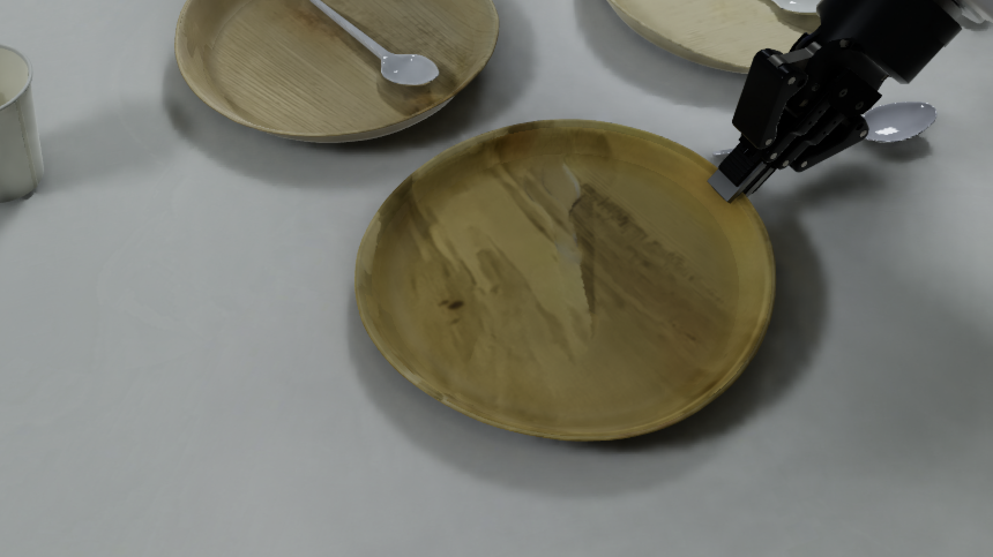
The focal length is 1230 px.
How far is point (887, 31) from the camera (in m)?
0.730
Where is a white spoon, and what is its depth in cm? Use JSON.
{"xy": [398, 68], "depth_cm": 94.4}
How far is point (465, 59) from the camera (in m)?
0.950
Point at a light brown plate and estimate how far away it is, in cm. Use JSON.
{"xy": [232, 64], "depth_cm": 95.5}
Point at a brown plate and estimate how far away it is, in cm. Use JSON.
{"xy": [453, 284], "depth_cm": 78.8}
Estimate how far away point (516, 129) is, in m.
0.848
